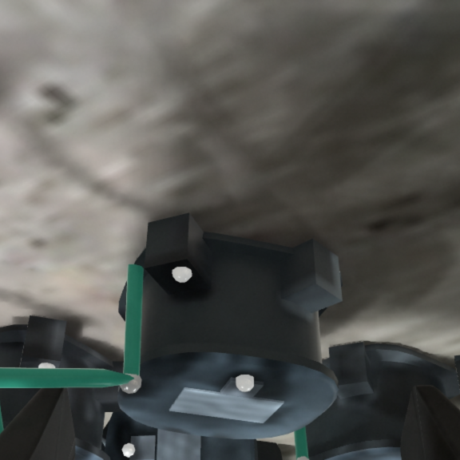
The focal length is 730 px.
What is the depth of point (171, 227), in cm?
11.0
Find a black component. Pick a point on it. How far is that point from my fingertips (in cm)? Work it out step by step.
Where the fingertips would meet: pixel (238, 412), depth ≈ 10.8 cm
Black component: pixel (235, 359), depth ≈ 10.4 cm
Ahead = object depth − fingertip depth = 10.4 − 10.8 = -0.4 cm
Right of the fingertips ≈ -0.1 cm
Down from the fingertips ≈ -0.9 cm
Straight-line distance = √(ahead² + right² + down²) = √((-0.4)² + (-0.1)² + (-0.9)²) = 1.0 cm
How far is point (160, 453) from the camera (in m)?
0.156
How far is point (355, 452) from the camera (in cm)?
13.7
